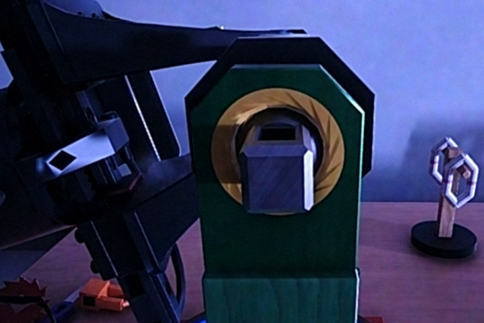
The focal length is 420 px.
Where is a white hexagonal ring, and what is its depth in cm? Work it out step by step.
Pixel: (446, 186)
Opposite edges: (455, 207), (463, 153)
Span in pixels = sqrt((463 - 455)^2 + (207 - 153)^2) = 55 px
True span: about 4.7 cm
Distance = focal length * true span / span in pixels = 420 * 4.7 / 55 = 35.9 cm
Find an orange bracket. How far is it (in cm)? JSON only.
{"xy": [93, 290], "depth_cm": 31.7}
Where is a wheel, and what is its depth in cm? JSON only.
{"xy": [3, 317], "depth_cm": 28.8}
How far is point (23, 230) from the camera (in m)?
0.150
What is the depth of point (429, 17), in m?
1.714
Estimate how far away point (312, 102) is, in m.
0.067
